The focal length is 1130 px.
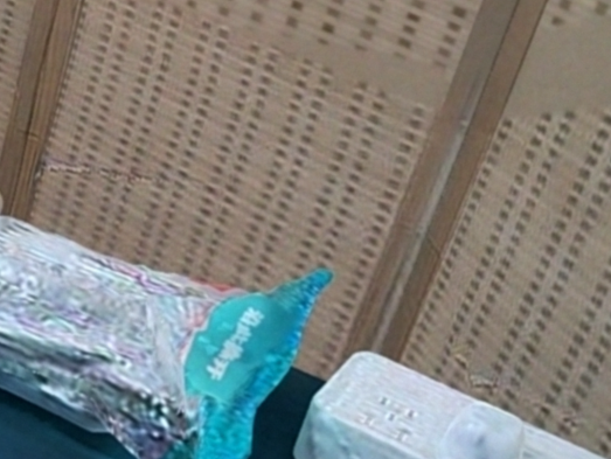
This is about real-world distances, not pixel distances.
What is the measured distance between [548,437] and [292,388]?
11.4 cm

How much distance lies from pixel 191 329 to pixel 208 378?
0.023 m

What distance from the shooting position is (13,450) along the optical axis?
1.339 feet

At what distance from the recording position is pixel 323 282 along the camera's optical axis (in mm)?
506

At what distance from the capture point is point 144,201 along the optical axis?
1251mm

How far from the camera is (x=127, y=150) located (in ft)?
4.112

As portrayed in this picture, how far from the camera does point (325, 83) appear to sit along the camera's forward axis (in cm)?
111.0

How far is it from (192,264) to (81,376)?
0.825 meters

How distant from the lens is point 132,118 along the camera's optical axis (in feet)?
4.082

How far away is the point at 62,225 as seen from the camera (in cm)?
132.2

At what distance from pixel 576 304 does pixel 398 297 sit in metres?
0.223

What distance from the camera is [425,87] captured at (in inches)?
41.51

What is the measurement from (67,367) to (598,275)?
580 mm

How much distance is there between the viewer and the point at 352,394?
464 mm

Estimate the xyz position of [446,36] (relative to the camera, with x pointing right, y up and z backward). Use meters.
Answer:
(0.126, 0.173, -1.036)

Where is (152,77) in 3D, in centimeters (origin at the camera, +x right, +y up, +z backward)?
(-16.5, 16.4, -122.2)

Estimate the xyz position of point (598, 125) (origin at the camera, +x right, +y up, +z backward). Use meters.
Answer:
(0.229, 0.081, -0.909)
